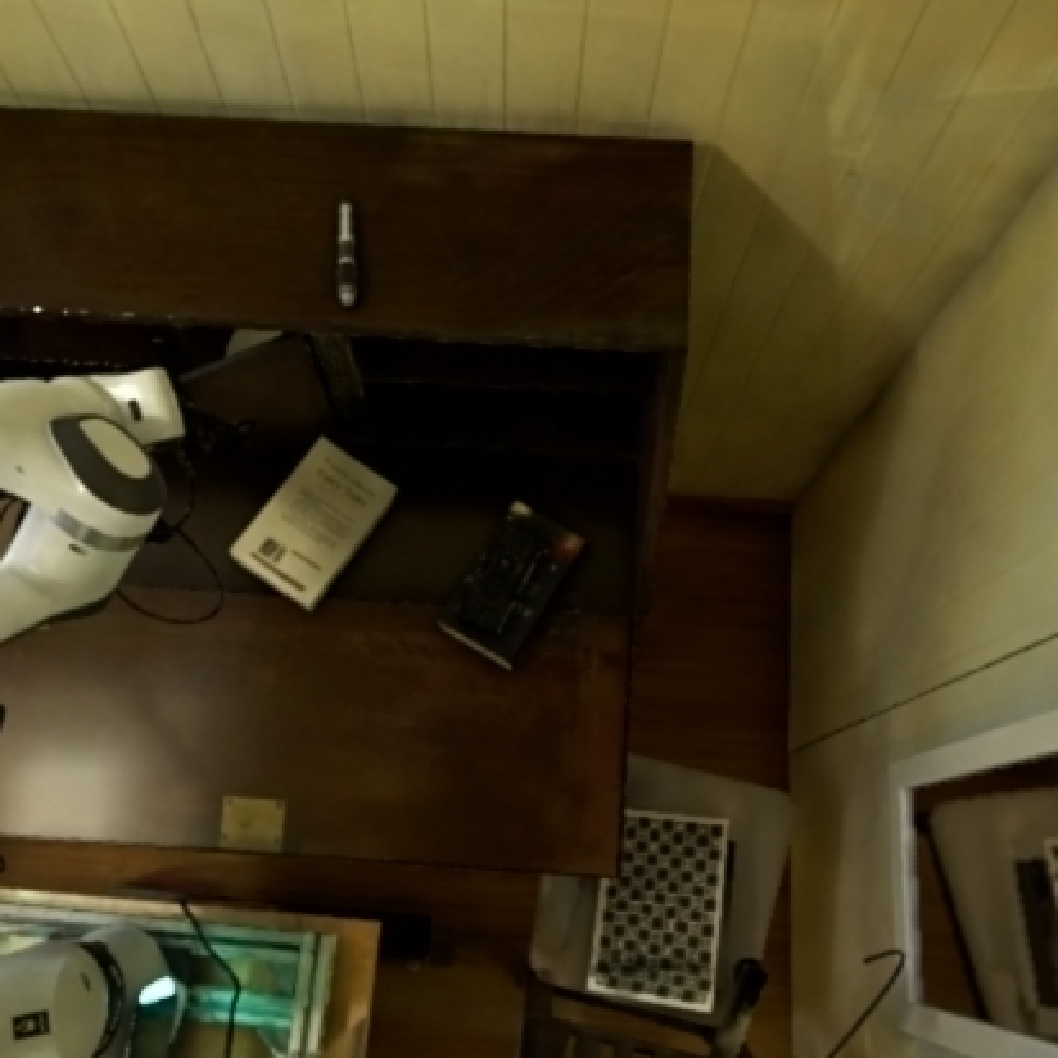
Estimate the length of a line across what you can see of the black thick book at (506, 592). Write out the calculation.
Actual size ~ 19.5 cm
Endpoints: (473, 646), (551, 521)
Size in pixels = sqrt((551 - 473)**2 + (646 - 521)**2) = 147 px
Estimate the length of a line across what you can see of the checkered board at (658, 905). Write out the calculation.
Actual size ~ 27.7 cm
Endpoints: (649, 1001), (668, 814)
Size in pixels = sqrt((668 - 649)**2 + (1001 - 814)**2) = 188 px
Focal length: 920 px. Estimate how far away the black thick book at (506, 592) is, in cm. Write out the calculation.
Distance = focal length * actual size / size in pixels = 920 * 19.5 / 147 = 122.0 cm
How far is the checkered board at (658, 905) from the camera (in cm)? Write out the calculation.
Distance = focal length * actual size / size in pixels = 920 * 27.7 / 188 = 135.6 cm
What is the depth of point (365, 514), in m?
1.21
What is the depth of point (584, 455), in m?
1.25
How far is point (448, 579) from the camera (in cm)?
121.4
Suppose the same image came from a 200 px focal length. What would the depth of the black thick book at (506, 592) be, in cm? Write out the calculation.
Distance = focal length * actual size / size in pixels = 200 * 19.5 / 147 = 26.5 cm
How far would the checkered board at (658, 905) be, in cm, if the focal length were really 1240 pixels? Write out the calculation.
Distance = focal length * actual size / size in pixels = 1240 * 27.7 / 188 = 182.7 cm
